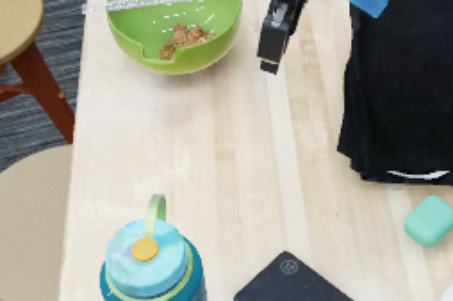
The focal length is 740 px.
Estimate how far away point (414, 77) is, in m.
1.021
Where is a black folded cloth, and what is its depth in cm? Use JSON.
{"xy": [409, 98], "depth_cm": 99.4}
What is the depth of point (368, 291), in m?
0.838
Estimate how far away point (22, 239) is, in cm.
124.2
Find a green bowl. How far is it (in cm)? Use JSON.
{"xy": [138, 31], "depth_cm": 107.0}
